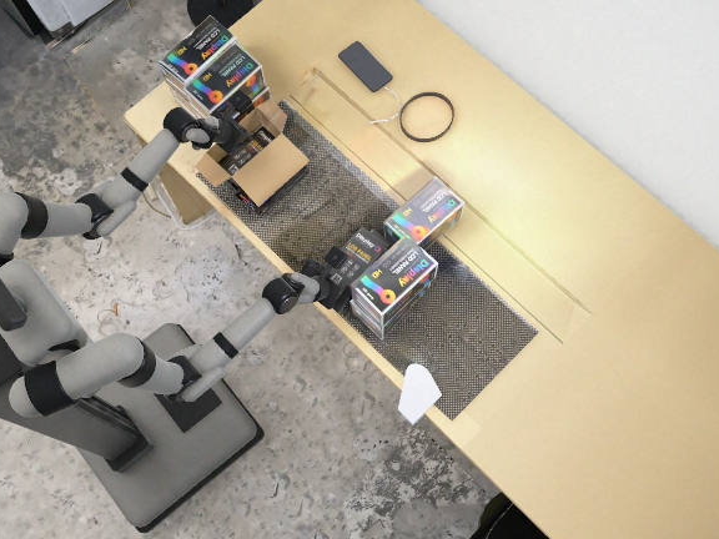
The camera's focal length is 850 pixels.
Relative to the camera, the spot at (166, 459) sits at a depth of 2.60 metres.
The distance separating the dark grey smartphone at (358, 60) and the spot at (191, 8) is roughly 1.26 metres.
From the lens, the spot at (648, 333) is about 2.09 metres away.
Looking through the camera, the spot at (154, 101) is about 2.33 metres away.
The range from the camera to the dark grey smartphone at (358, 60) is 2.35 metres.
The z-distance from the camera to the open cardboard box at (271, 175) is 2.16 metres.
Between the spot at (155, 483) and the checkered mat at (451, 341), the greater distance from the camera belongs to the spot at (155, 483).
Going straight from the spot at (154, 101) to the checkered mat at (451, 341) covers 1.04 metres.
